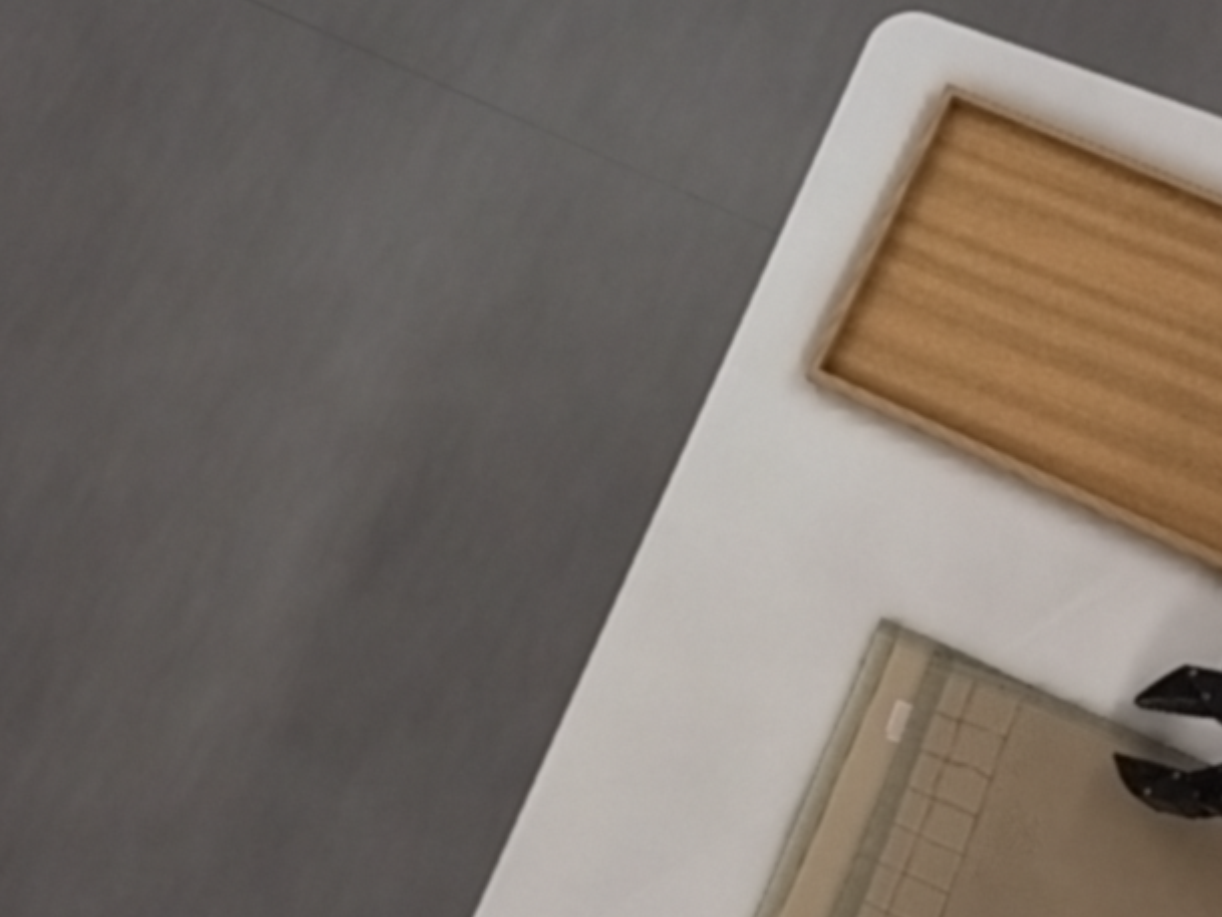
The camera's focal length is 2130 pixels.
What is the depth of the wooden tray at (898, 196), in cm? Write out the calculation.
Actual size ≈ 25.8 cm
Endpoints: (811, 375), (954, 84)
Size in pixels = √((954 − 811)² + (375 − 84)²) = 324 px
Distance = focal length × actual size ÷ size in pixels = 2130 × 25.8 ÷ 324 = 169.6 cm
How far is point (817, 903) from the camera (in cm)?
153.9
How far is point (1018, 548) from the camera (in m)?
1.593
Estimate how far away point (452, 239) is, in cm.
261.1
